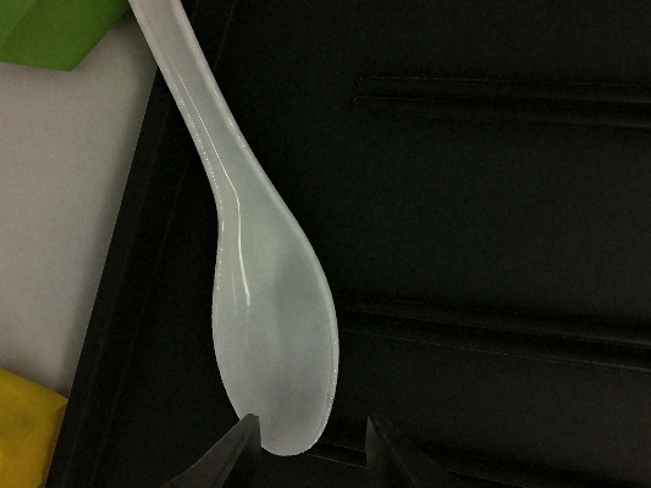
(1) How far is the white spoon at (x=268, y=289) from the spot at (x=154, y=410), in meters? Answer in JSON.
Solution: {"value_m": 0.065}
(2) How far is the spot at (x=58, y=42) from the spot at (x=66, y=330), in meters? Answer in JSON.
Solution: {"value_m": 0.099}
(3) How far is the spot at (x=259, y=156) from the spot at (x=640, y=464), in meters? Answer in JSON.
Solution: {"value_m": 0.144}
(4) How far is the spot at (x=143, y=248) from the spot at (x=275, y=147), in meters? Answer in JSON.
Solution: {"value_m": 0.053}
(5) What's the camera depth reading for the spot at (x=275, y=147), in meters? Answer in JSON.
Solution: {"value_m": 0.159}
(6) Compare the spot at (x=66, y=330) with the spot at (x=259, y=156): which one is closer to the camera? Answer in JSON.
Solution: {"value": "spot at (x=259, y=156)"}
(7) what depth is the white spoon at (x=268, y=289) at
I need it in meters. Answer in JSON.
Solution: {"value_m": 0.165}
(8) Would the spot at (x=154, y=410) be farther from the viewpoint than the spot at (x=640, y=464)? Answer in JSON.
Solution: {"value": true}
